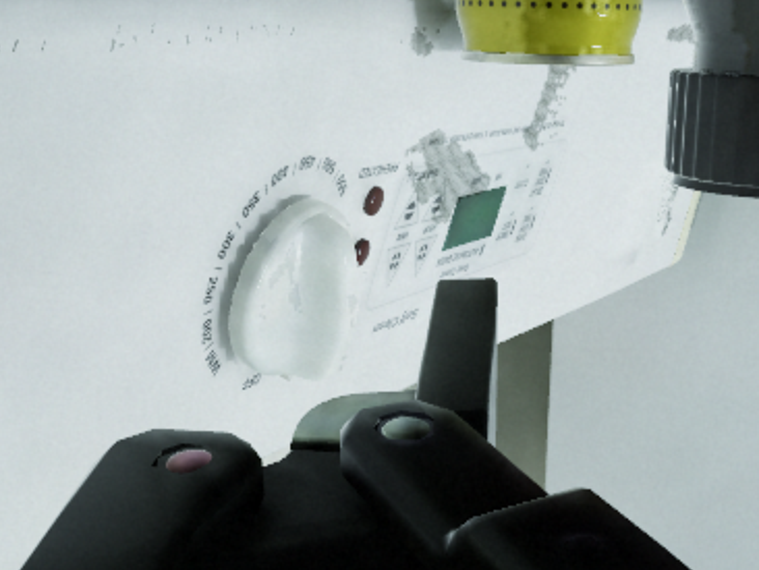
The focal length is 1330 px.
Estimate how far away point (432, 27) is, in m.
0.405
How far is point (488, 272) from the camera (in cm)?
54.3
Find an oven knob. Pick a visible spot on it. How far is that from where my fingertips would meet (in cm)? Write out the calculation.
Where the fingertips would meet: at (753, 339), depth ≈ 17.1 cm
Oven knob: at (314, 272), depth ≈ 36.9 cm
Forward = object depth - fingertip depth = 36.9 - 17.1 = 19.8 cm
Right of the fingertips ≈ -8.4 cm
Down from the fingertips ≈ -3.1 cm
Distance = √(forward² + right² + down²) = √(19.8² + (-8.4)² + (-3.1)²) = 21.7 cm
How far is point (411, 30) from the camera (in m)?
0.393
